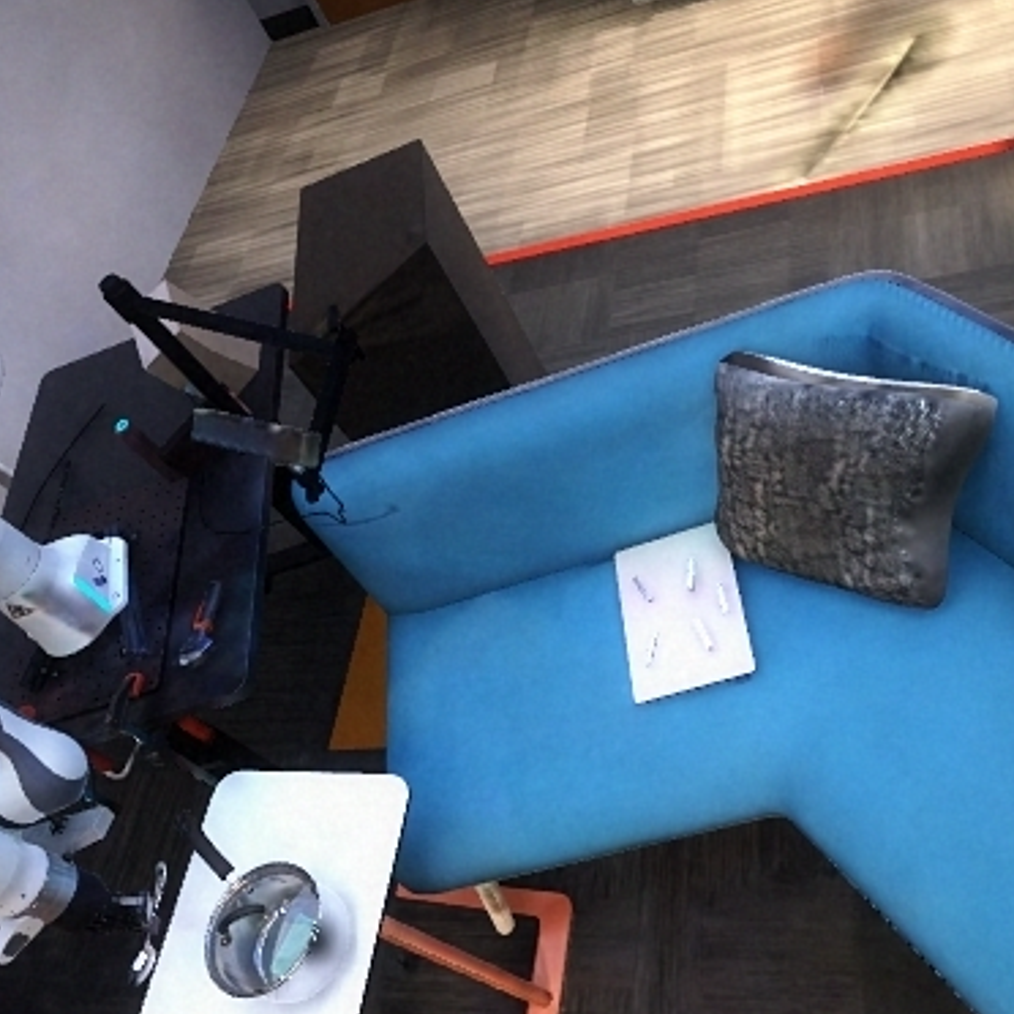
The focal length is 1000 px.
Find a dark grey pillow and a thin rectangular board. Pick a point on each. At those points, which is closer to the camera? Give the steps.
Dark grey pillow: at (881, 486), depth ≈ 141.8 cm
Thin rectangular board: at (682, 639), depth ≈ 164.6 cm
Depths: 141.8 < 164.6
Answer: dark grey pillow
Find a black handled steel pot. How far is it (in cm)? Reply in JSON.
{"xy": [336, 944], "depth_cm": 133.7}
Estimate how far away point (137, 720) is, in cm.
154.4
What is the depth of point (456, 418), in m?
1.623
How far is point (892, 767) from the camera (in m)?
1.433
